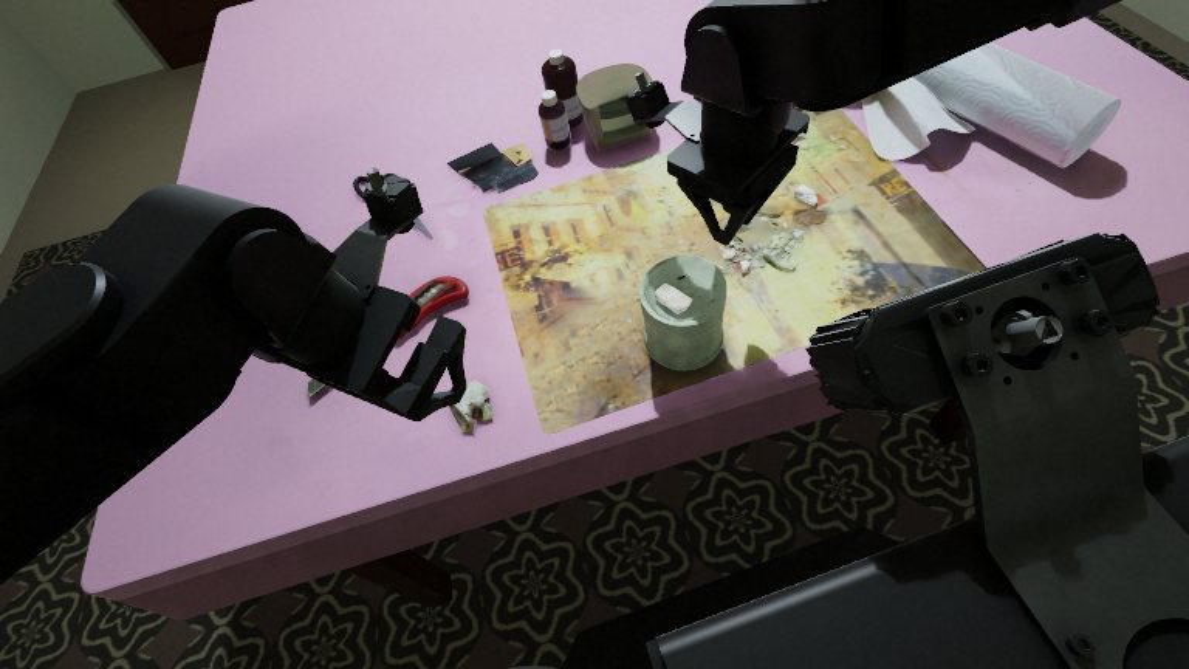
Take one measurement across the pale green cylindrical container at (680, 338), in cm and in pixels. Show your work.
Physical span ≈ 10.9 cm
Edge pixels: (683, 255), (683, 370)
Apparent span = 370 - 255 = 115 px
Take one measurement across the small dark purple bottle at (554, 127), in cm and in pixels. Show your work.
Physical span ≈ 6.0 cm
Edge pixels: (551, 106), (559, 150)
Apparent span = √((559 - 551)² + (150 - 106)²) = 45 px
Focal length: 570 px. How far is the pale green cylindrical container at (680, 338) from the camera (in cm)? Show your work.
Distance = focal length · physical span / apparent span = 570 · 10.9 / 115 = 54.0 cm
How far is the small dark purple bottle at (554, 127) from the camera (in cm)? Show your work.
Distance = focal length · physical span / apparent span = 570 · 6.0 / 45 = 76.0 cm
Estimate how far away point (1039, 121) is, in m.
0.615
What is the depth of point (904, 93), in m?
0.677
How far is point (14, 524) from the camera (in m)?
0.236
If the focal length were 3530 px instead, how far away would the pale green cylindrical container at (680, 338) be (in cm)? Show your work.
Distance = focal length · physical span / apparent span = 3530 · 10.9 / 115 = 334.6 cm
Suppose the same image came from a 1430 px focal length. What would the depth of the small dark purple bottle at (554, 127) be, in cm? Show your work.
Distance = focal length · physical span / apparent span = 1430 · 6.0 / 45 = 190.7 cm
